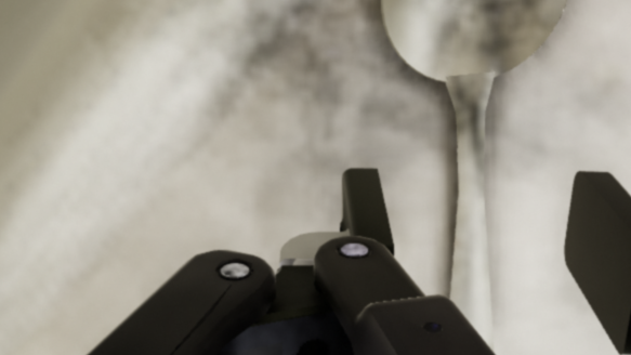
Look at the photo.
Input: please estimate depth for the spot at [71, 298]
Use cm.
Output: 21
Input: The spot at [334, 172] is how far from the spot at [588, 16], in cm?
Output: 7
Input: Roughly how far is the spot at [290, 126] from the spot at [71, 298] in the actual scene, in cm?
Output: 7
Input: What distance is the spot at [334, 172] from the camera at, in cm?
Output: 20
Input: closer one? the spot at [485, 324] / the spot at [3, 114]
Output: spot at [3, 114]
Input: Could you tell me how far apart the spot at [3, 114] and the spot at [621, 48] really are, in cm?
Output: 14
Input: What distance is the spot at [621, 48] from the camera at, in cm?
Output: 19
